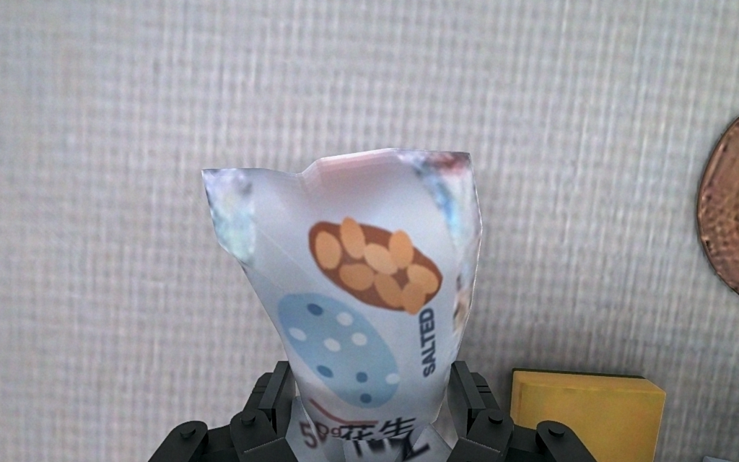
the white snack bag seen at column 408, row 268 depth from viewpoint (mm): 156
point column 177, row 451 depth from viewpoint (mm): 124
point column 506, row 200 depth from viewpoint (mm): 264
point column 181, row 128 depth from viewpoint (mm): 258
point column 452, row 41 depth from viewpoint (mm): 253
